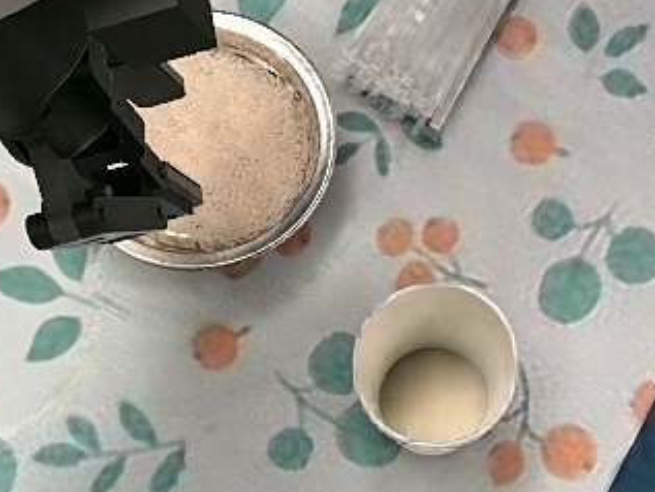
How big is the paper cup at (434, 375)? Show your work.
Actual span ≈ 7.3 cm
Edges: (434, 281), (434, 448)
Span in pixels = 448 - 281 = 167 px
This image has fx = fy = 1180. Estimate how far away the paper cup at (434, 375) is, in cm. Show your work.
Distance = focal length * actual span / span in pixels = 1180 * 7.3 / 167 = 51.6 cm
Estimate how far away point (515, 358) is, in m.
0.503
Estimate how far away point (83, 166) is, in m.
0.417
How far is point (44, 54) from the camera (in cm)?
33.8
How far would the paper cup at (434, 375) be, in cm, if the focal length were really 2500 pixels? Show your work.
Distance = focal length * actual span / span in pixels = 2500 * 7.3 / 167 = 109.3 cm
